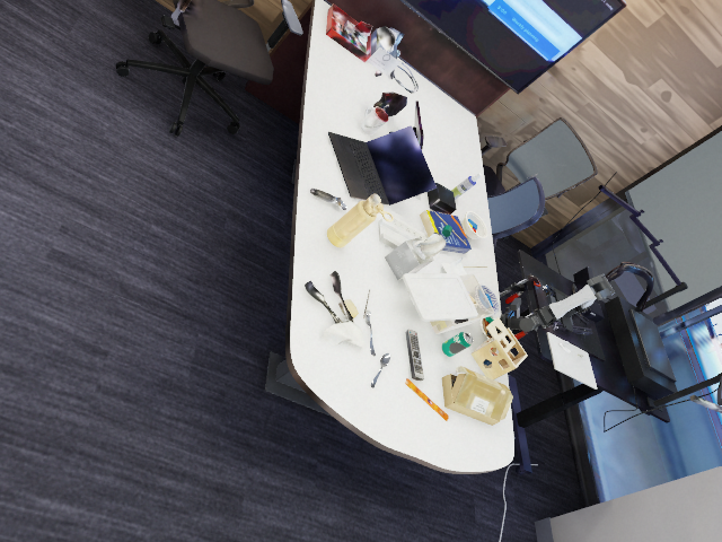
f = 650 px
the chair located at x=212, y=32 camera depth	3.09 m
range to the yellow water bottle located at x=348, y=223	2.39 m
distance from the white rectangular slab located at x=564, y=356 to the yellow water bottle located at x=348, y=223	1.19 m
estimated depth of the laptop located at x=388, y=162	2.91 m
